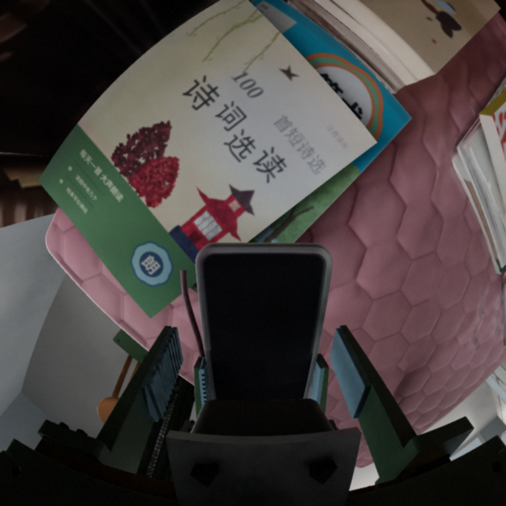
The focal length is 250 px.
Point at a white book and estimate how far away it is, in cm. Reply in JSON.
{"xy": [482, 156], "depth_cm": 19.7}
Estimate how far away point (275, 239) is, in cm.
21.7
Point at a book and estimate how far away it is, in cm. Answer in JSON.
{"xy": [375, 57], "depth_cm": 15.9}
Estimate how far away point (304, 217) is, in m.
0.211
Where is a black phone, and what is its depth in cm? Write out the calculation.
Position in the image: (261, 323)
Edges: (189, 321), (324, 321)
Size in pixels = 324 - 189 = 135 px
Real size ~ 9.2 cm
Distance = focal length * real size / size in pixels = 250 * 9.2 / 135 = 17.0 cm
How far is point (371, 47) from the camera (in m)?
0.151
